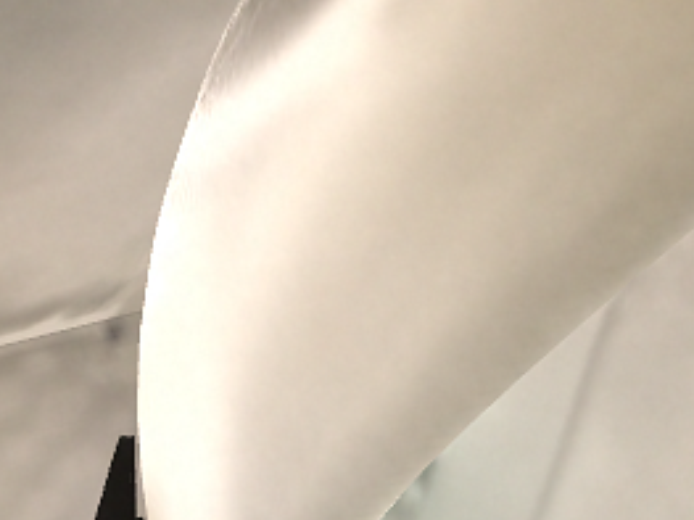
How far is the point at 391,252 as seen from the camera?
70 mm

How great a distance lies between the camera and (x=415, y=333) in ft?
0.22

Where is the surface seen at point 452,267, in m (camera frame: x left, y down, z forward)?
(-0.005, 0.000, 0.067)

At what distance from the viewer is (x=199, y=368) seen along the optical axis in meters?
0.09

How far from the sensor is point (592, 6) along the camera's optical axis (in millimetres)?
63

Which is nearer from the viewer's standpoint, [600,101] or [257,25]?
[600,101]

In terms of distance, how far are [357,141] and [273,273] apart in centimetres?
1.1

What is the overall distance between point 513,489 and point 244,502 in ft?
0.40

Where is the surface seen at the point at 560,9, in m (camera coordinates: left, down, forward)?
(-0.010, -0.012, 0.064)

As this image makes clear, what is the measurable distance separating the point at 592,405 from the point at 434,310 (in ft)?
0.49

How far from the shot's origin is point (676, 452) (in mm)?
216

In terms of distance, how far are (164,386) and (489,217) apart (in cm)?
4.1

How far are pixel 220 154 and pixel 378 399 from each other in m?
0.03

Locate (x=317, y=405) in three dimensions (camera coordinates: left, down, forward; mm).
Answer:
(2, 8, 76)

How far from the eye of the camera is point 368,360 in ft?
0.23

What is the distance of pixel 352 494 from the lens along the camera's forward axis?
0.236 feet

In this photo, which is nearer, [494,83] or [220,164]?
[494,83]

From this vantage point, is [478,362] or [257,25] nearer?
[478,362]

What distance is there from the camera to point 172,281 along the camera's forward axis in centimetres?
9.7

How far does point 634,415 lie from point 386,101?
151 millimetres

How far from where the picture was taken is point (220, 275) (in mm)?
87
